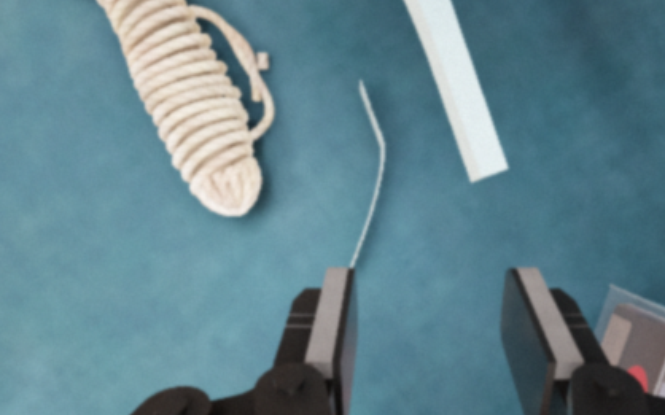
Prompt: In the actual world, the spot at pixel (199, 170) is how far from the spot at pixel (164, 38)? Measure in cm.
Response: ~5.9 cm

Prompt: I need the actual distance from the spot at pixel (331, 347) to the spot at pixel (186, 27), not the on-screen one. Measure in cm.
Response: ~20.2 cm

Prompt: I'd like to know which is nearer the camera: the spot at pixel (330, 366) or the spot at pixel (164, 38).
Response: The spot at pixel (330, 366)

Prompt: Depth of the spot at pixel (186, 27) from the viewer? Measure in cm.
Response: ~26.5 cm

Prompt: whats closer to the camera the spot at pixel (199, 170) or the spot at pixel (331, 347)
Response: The spot at pixel (331, 347)

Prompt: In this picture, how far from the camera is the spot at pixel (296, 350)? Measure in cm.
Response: ~11.2 cm

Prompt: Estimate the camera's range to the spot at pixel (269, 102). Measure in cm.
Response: ~28.5 cm

